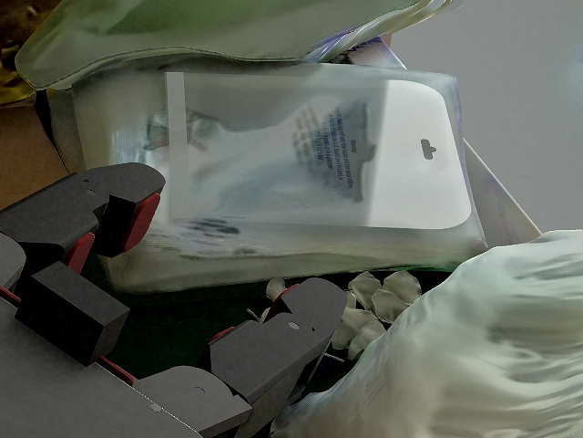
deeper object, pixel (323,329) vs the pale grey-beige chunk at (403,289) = pale grey-beige chunk at (403,289)
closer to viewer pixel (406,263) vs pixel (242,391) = pixel (242,391)
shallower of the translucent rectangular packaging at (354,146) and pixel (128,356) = pixel (128,356)
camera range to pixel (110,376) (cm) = 58.6
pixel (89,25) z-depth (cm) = 95.5
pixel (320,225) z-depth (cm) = 82.5
